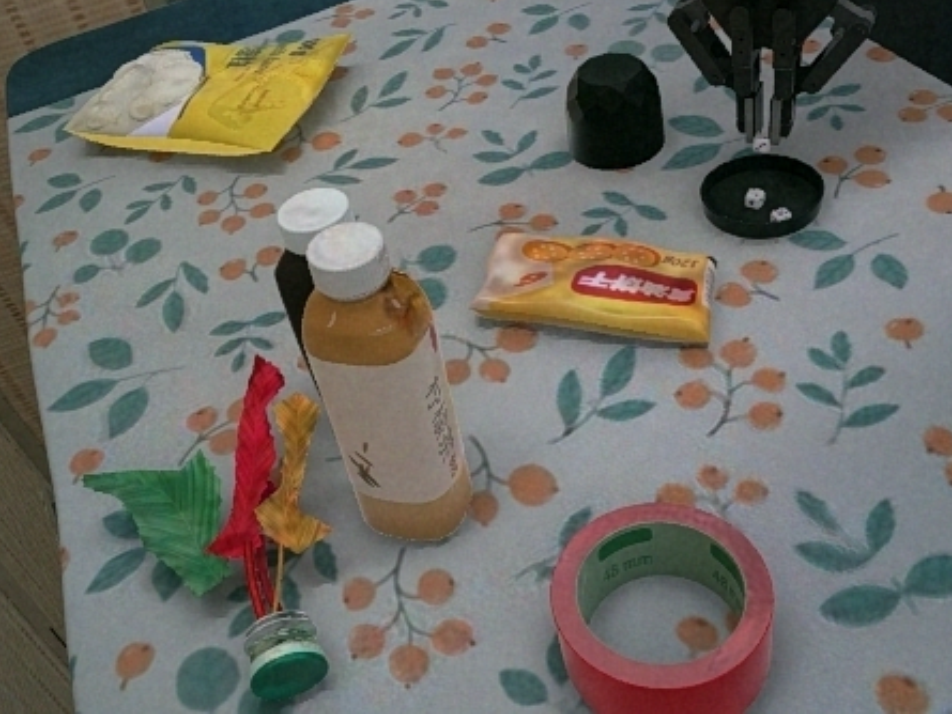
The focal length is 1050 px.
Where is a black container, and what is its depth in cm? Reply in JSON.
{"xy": [621, 127], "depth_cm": 78.9}
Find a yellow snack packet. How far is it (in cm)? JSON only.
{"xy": [627, 304], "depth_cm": 66.5}
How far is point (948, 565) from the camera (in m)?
0.519
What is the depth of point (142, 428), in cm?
69.9
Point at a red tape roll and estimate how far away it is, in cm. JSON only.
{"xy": [597, 561], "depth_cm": 51.9}
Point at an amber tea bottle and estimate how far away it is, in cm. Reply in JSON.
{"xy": [407, 385], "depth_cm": 50.6}
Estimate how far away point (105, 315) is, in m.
0.799
